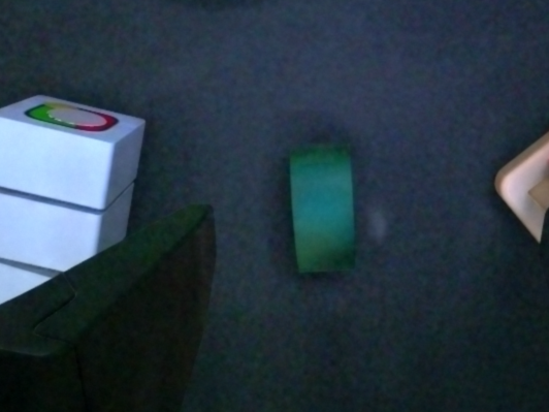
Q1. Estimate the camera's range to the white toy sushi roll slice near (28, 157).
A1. 189 millimeters

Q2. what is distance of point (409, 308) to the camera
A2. 237 millimeters

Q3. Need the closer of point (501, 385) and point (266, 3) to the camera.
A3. Point (266, 3)

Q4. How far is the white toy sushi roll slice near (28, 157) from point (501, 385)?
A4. 187 millimeters

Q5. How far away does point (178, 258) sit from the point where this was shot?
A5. 89 millimeters

